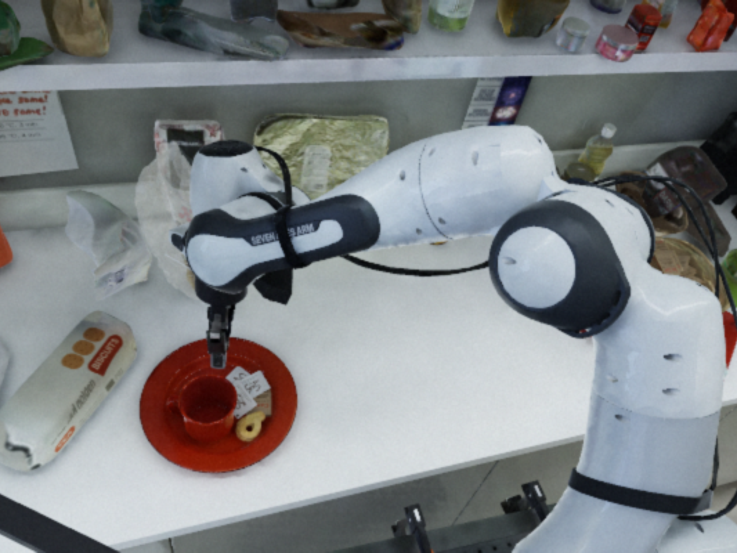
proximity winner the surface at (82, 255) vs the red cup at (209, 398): red cup at (209, 398)
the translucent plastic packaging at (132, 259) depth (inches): 46
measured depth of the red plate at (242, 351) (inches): 47
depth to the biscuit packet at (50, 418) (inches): 39
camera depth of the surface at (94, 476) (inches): 40
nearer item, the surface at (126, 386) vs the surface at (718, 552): surface at (718, 552)
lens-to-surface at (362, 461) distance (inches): 43
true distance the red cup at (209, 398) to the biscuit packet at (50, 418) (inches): 10
